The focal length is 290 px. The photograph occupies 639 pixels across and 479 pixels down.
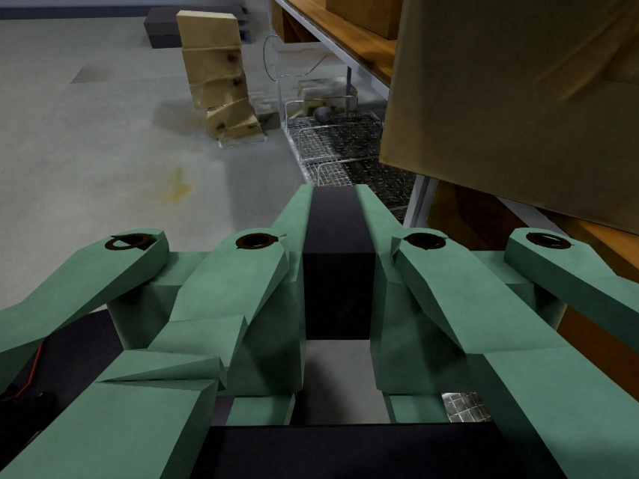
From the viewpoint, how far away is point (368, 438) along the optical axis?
0.023m

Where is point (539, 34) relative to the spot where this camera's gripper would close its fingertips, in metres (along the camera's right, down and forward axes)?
(0.169, -0.154, 0.118)

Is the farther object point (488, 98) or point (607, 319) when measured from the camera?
point (488, 98)

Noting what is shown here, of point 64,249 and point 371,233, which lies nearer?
point 371,233

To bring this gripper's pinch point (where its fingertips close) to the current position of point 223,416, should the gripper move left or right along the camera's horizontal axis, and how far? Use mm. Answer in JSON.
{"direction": "left", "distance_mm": 187}

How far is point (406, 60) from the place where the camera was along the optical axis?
0.276 metres

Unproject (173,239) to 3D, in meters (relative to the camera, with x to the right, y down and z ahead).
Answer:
(-0.679, -0.001, 1.396)

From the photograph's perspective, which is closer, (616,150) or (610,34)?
(610,34)

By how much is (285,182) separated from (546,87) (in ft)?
5.013

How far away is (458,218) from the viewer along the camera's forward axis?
1.551 feet

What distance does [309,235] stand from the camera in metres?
0.062

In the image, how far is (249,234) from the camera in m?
0.048

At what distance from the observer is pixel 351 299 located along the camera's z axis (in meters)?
0.061

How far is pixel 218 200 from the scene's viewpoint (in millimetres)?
1593

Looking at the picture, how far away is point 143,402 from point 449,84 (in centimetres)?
32.6

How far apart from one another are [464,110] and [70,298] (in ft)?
1.070

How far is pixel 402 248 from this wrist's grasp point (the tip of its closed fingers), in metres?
0.060

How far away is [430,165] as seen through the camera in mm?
330

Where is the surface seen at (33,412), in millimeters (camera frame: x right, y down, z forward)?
(-528, 320, 567)

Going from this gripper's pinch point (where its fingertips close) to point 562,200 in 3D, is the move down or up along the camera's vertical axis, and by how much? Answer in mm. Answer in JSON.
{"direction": "up", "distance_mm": 33}

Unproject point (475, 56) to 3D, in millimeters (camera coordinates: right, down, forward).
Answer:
(138, -161, 248)

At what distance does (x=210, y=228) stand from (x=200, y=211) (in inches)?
5.95

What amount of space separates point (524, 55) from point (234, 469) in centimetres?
32.2

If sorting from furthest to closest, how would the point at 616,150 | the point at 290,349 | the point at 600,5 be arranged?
the point at 616,150
the point at 600,5
the point at 290,349

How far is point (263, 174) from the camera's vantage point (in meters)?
1.763

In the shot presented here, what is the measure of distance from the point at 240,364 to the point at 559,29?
0.314 metres

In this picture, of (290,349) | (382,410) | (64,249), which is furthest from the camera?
(64,249)
